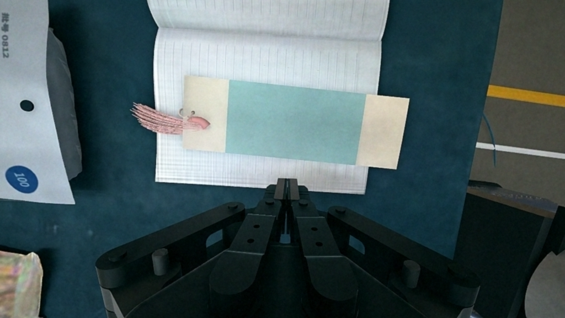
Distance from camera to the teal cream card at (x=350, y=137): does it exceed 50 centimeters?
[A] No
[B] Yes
A
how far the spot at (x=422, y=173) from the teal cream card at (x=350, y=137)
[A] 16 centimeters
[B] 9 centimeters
B
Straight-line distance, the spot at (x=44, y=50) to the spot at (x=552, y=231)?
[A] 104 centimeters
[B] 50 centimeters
B
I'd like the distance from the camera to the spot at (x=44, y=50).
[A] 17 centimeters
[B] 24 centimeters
A
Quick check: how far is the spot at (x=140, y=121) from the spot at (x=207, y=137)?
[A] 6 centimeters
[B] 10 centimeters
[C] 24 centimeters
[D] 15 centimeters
A
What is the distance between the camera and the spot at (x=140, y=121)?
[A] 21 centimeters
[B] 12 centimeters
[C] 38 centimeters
A
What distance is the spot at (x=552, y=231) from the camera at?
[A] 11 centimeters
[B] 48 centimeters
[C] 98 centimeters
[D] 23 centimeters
D
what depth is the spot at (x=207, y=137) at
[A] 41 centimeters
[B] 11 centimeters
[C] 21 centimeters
C
